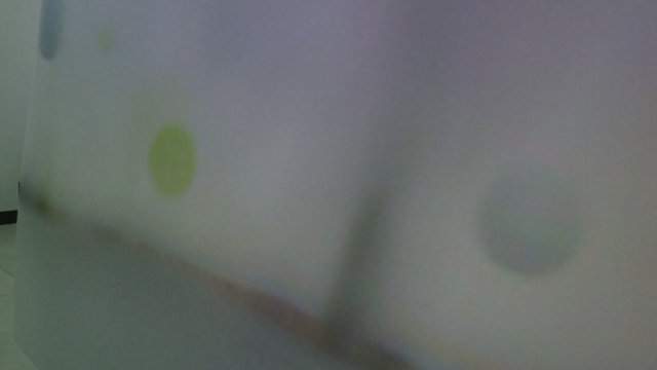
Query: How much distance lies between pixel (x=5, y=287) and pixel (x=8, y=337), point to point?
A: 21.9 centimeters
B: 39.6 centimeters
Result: B
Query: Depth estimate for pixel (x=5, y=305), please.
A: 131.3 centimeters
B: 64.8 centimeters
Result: A
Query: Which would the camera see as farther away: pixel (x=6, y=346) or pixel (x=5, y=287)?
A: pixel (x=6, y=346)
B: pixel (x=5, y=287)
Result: B
